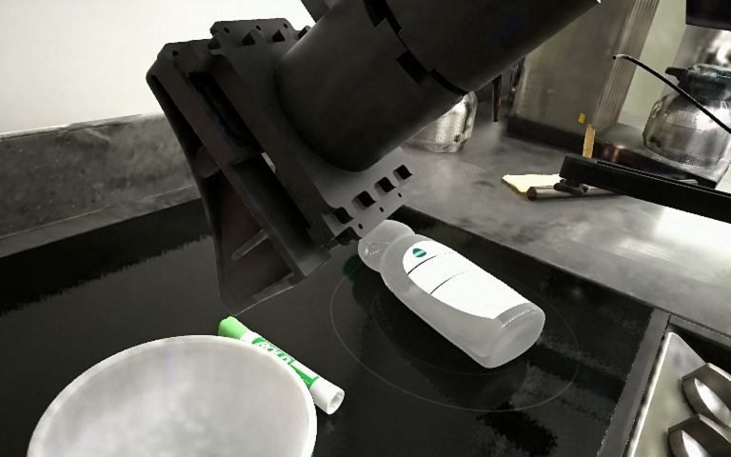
Q1. which is deeper the spot at pixel (x=115, y=344) or the spot at pixel (x=342, y=192)
A1. The spot at pixel (x=115, y=344)

Q2. Tell me how far into the scene the plastic bottle at (x=416, y=278) sits, measured from the camera.
A2. 46.0 centimetres

Q3. in the picture how much farther away the spot at pixel (x=450, y=167) is than the spot at pixel (x=88, y=189)
A3. 30.1 centimetres

